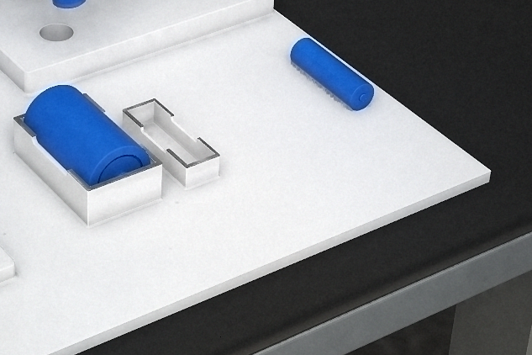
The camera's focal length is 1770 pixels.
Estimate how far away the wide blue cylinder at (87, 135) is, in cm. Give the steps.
Actual size: about 3.1 cm
Opposite edges: (61, 165), (106, 115)
Size in pixels = sqrt((106 - 61)^2 + (165 - 115)^2) = 67 px
Distance = focal length * actual size / size in pixels = 1770 * 3.1 / 67 = 81.9 cm
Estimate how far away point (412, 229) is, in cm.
79.3
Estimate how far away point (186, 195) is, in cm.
79.9
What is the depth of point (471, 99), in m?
0.878
